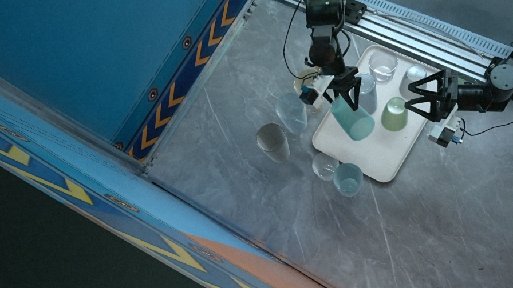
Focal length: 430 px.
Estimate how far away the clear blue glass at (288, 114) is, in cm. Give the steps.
True span ≈ 7.6 cm
Edges: (280, 119), (305, 107)
Apparent span = √((305 - 280)² + (119 - 107)²) = 28 px
Depth = focal length · true span / apparent span = 430 · 7.6 / 28 = 116.7 cm
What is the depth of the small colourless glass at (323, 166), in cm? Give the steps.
True span ≈ 7.7 cm
Edges: (319, 177), (330, 152)
Apparent span = √((330 - 319)² + (177 - 152)²) = 27 px
Depth = focal length · true span / apparent span = 430 · 7.7 / 27 = 122.6 cm
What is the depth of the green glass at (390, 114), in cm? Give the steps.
True span ≈ 7.2 cm
Edges: (381, 114), (408, 114)
Apparent span = 408 - 381 = 27 px
Depth = focal length · true span / apparent span = 430 · 7.2 / 27 = 114.7 cm
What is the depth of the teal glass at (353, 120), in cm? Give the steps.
True span ≈ 13.2 cm
Edges: (333, 100), (368, 135)
Apparent span = √((368 - 333)² + (135 - 100)²) = 49 px
Depth = focal length · true span / apparent span = 430 · 13.2 / 49 = 115.8 cm
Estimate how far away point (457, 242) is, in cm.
116.9
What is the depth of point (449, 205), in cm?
119.6
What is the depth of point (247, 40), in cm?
143.5
